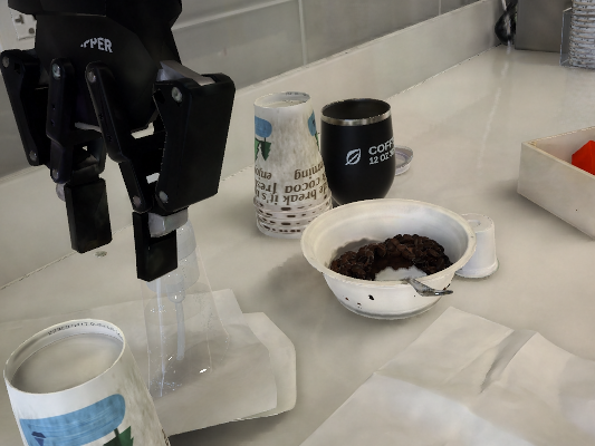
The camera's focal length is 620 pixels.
Operator: what is distance between the clear soap dispenser at pixel 181,336 and the white bowl at pixel 380,225
(in cm) Tell me briefly.
Robot: About 24.6 cm apart.
Operator: What's the distance to the white bowl at pixel 380,225 from the camera position in cm? Tell me briefly.
Robot: 62.0 cm.
Operator: How far into the scene is the clear soap dispenser at pixel 181,336, counting from the camera in cm? Tell me briefly.
Robot: Roughly 45.9 cm from the viewpoint.
Operator: Tell me how far into the scene the spot at 219,413 sits, measured from the camera. (in cm) Tell me briefly.
Robot: Depth: 42.5 cm.
Operator: Tell me the distance from the camera to the spot at 57,308. (in cm) Tell me briefly.
Robot: 60.5 cm or so.
Operator: Find which of the spot at 483,409 and the spot at 240,303 lies farther from the camera. Answer in a sentence.
Robot: The spot at 240,303 lies farther out.
